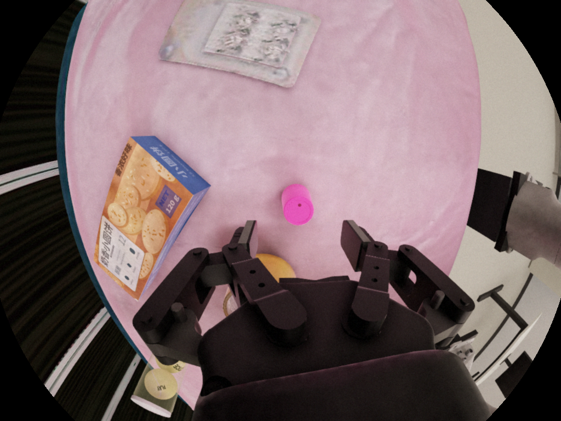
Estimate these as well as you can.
- Check whether the distance from the camera to the pink cup at 299,212 is below 70 mm.
- no
- distance from camera to point 343,36? (Unit: mm)
- 160 mm
- What's the straight distance from the pink cup at 299,212 over to point 453,91? (Unit: mm)
- 277 mm
- Depth to point 453,91, please. (Unit: mm)
- 171 mm
